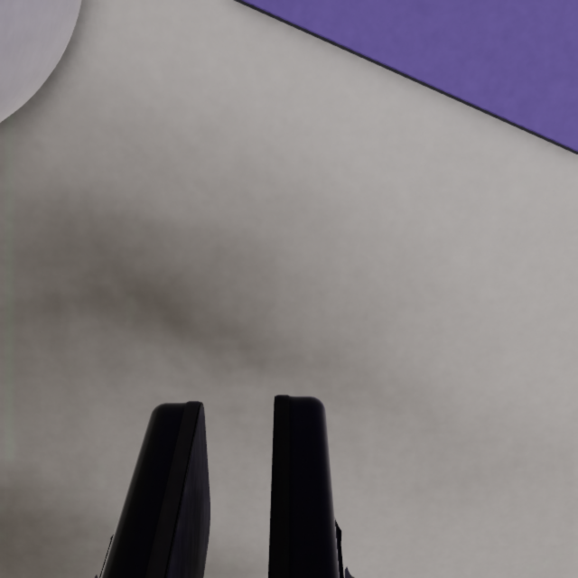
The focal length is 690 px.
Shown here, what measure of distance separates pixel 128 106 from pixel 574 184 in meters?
0.107

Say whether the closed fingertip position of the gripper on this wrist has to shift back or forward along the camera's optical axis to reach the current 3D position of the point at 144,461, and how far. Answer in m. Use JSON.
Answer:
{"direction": "back", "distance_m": 0.017}

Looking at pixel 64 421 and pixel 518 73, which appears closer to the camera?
pixel 518 73

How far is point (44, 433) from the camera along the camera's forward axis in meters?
0.198

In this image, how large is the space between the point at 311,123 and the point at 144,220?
47mm

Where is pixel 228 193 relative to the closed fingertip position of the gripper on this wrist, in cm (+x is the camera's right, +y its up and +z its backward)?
(-0.8, 4.6, -7.5)

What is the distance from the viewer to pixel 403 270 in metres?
0.176

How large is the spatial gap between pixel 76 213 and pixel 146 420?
0.063 metres

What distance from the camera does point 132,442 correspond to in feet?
0.654

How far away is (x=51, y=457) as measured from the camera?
20.2 cm

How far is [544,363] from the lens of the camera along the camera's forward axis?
187mm

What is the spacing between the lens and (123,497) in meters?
0.208

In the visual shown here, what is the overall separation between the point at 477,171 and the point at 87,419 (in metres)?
0.125

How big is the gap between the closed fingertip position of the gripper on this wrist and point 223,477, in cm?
11.8

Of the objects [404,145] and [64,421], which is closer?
[404,145]

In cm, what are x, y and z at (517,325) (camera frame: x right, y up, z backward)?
(6.0, -1.0, -18.2)

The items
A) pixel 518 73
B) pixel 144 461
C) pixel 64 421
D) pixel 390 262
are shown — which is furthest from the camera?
pixel 64 421

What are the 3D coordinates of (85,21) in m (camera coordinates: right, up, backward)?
(-0.045, 0.059, -0.151)

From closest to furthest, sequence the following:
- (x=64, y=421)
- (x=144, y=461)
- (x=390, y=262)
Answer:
(x=144, y=461)
(x=390, y=262)
(x=64, y=421)

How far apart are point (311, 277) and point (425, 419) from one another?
5.5 cm

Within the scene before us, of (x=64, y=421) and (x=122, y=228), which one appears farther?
(x=64, y=421)

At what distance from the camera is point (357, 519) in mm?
211

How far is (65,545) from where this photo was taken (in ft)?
0.711

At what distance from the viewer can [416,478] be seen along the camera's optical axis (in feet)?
0.670

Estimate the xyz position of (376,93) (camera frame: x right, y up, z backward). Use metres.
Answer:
(0.020, 0.045, -0.157)

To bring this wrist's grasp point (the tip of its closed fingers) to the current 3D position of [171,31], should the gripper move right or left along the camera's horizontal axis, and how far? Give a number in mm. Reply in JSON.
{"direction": "left", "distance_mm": 20}

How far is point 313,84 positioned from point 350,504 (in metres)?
0.124
